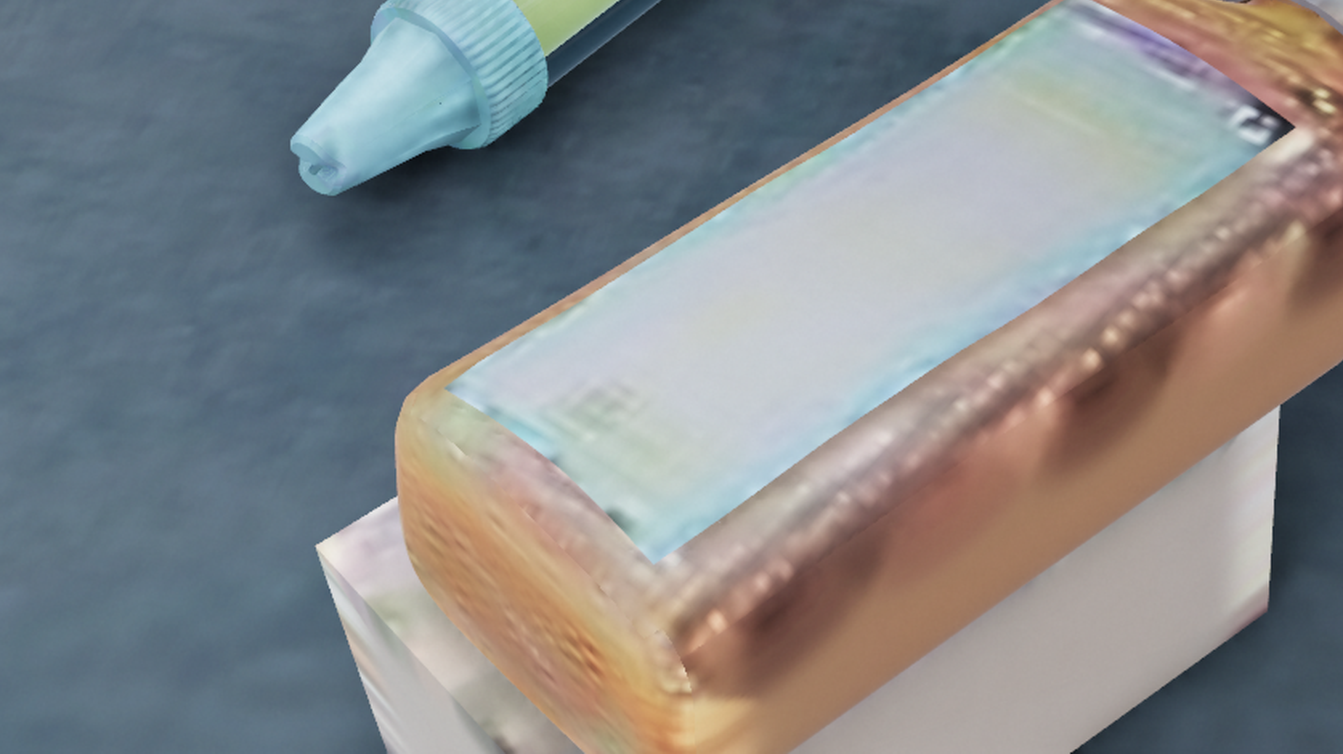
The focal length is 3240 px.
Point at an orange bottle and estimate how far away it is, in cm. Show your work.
Position in the image: (1173, 291)
Opposite edges: (794, 159), (1044, 572)
Apparent size = sqrt((1044 - 794)^2 + (572 - 159)^2) = 483 px
Physical size ≈ 6.3 cm
Distance = focal length * physical size / apparent size = 3240 * 6.3 / 483 = 42.3 cm
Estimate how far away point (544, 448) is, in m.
0.395
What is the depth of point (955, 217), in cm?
42.1
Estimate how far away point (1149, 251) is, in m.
0.418
